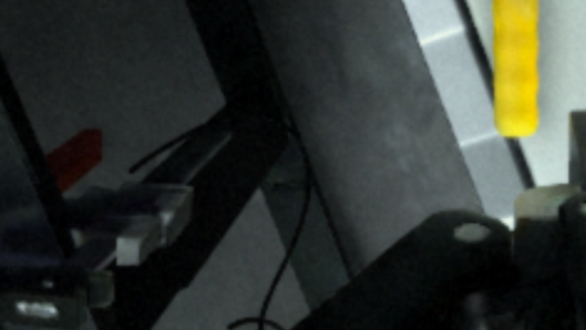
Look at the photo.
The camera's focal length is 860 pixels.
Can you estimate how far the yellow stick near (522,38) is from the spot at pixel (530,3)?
0.010 meters
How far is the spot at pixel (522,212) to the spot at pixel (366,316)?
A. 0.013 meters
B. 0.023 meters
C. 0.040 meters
C.
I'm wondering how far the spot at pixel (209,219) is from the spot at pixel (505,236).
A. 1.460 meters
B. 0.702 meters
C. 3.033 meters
B.
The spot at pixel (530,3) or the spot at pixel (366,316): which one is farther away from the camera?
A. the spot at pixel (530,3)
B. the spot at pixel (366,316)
A.
